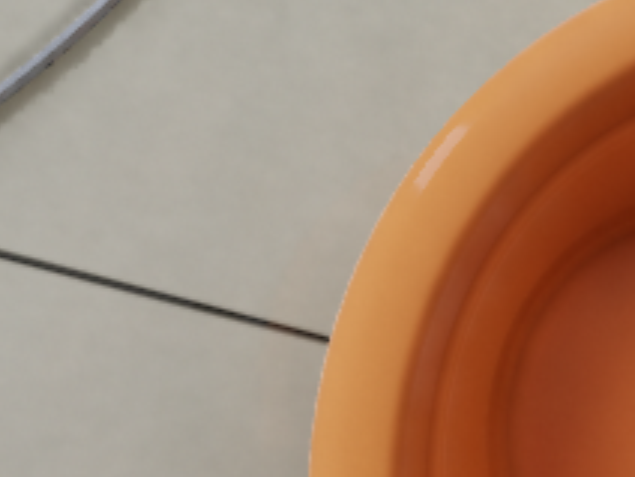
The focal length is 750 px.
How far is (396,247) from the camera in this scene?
0.193 m

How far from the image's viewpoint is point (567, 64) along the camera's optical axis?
19.2 cm

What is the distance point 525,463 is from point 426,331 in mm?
127

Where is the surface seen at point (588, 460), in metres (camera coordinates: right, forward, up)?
(0.106, 0.288, -0.085)

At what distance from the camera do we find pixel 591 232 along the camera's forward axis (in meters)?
0.286

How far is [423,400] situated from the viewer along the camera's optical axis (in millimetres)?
206

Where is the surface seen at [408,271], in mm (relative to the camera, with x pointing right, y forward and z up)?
(24, 192, -8)

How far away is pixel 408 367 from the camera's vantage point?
191 mm

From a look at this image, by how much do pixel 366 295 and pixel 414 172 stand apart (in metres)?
0.035

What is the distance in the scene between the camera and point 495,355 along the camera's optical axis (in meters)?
0.276

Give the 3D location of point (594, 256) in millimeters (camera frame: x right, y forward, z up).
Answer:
(113, 295, -7)

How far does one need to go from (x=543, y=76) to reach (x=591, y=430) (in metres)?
0.159

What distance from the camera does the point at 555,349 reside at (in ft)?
0.965

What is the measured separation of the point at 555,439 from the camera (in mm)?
291

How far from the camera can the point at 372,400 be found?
0.190 m

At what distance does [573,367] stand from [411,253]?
135 millimetres
